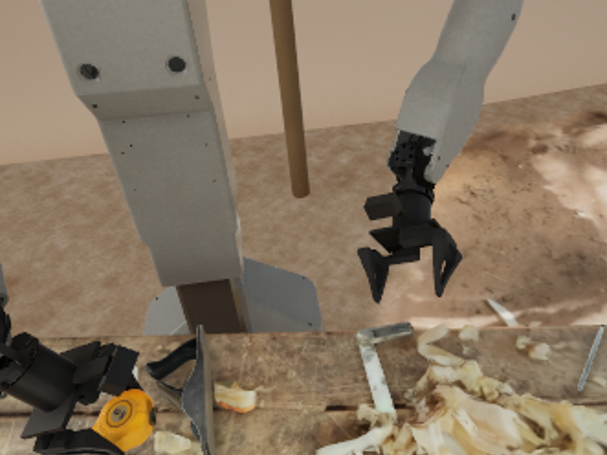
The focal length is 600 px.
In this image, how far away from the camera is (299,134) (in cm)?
249.6

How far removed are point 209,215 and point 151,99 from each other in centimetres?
27.0

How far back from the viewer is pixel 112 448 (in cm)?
69.8

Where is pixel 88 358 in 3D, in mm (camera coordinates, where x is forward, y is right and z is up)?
(697, -229, -145)

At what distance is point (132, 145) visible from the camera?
3.460 ft

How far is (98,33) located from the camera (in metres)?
0.87

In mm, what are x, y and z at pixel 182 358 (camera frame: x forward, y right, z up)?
(950, -178, -202)

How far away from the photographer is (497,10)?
87.5 centimetres

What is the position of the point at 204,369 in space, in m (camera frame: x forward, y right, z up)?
(0.903, -0.138, -0.209)

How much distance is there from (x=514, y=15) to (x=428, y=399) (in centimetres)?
59.7

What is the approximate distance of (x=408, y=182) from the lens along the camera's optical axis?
867mm

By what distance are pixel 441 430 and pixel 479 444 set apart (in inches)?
2.38

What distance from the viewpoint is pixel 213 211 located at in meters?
1.16

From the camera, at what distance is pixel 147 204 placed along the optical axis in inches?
44.65

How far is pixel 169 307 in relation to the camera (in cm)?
172.9

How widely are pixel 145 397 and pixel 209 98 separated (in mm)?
476
